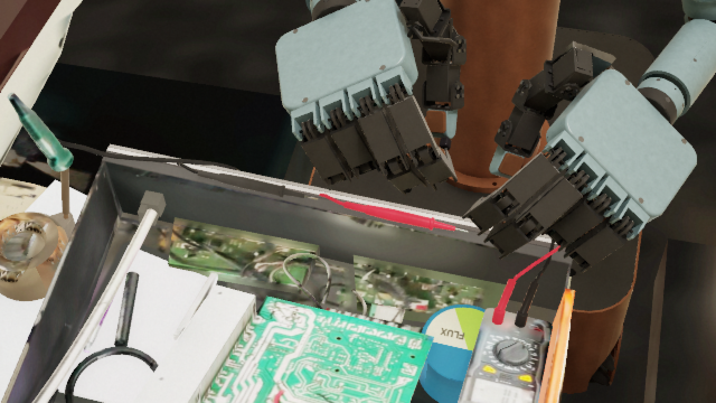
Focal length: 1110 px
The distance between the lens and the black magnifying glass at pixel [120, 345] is 1.03 m.
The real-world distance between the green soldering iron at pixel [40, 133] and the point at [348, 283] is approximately 0.32 m.
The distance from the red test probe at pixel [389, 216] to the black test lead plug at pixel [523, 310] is 0.15 m.
